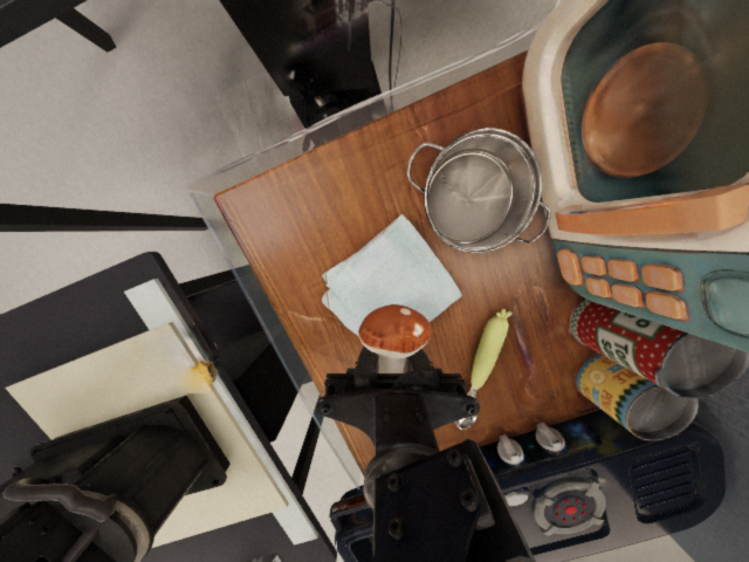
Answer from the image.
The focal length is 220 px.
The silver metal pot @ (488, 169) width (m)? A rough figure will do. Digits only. 0.10
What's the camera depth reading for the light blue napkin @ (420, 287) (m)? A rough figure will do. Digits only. 0.23
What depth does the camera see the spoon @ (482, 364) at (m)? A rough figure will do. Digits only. 0.24
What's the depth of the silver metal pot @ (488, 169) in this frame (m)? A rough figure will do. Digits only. 0.21
